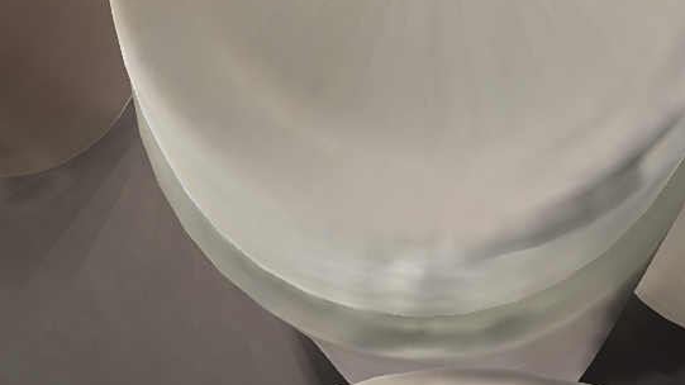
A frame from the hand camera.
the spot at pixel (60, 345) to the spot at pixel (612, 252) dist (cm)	15.2
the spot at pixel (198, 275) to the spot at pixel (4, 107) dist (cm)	4.8
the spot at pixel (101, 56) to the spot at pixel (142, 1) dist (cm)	13.8
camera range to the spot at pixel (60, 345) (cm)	25.5
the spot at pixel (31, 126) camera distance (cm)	23.7
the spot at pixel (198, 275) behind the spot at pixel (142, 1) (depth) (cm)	15.3
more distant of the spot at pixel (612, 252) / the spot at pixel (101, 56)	spot at pixel (101, 56)
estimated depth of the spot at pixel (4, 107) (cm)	22.5
